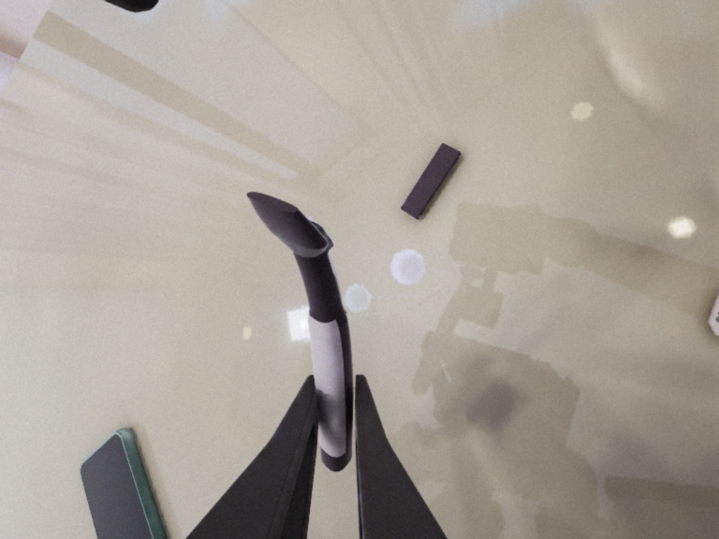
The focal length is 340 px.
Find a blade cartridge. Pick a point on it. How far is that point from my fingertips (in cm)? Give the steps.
Where the fingertips would meet: at (337, 385), depth: about 12.3 cm
Blade cartridge: at (438, 176), depth: about 17.1 cm
Ahead = object depth - fingertip depth = 17.1 - 12.3 = 4.8 cm
Right of the fingertips: about 4.8 cm
Down from the fingertips: about -8.9 cm
Straight-line distance = sqrt(ahead^2 + right^2 + down^2) = sqrt(4.8^2 + 4.8^2 + (-8.9)^2) = 11.2 cm
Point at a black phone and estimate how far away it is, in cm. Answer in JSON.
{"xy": [110, 469], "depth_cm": 28.3}
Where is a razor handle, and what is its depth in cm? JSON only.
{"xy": [326, 313], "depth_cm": 9.0}
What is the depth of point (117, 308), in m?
0.31
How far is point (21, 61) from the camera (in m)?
0.45
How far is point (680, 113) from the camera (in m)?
0.13
